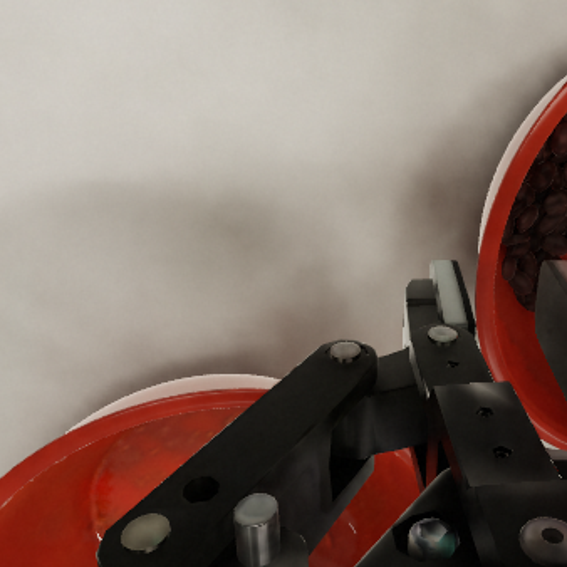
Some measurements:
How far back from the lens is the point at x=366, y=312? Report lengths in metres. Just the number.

0.249

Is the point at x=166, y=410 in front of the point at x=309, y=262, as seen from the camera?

Yep

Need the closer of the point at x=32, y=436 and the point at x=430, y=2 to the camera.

point at x=430, y=2

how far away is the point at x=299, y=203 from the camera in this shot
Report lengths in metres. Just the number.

0.228

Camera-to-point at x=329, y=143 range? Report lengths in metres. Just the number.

0.221

